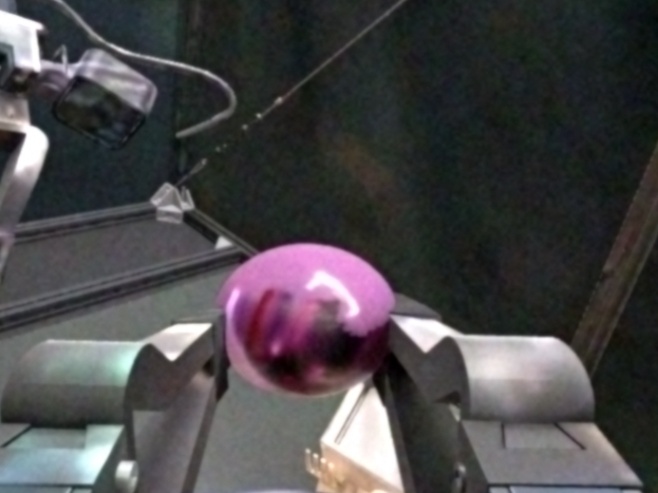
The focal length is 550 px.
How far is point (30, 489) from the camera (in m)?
0.07
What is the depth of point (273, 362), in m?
0.13
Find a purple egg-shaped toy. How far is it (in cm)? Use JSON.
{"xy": [335, 333], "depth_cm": 12.2}
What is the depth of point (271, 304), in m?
0.13
